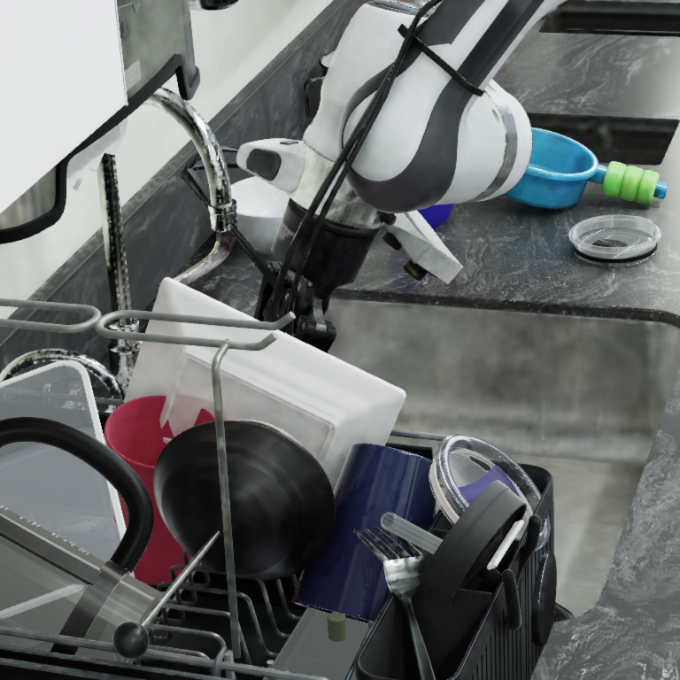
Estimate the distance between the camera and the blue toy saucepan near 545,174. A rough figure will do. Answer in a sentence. Its depth is about 2.1 m.
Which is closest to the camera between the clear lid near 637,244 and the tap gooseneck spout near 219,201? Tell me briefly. Closer: the tap gooseneck spout
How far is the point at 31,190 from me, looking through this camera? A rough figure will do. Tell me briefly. Around 1.3 m.
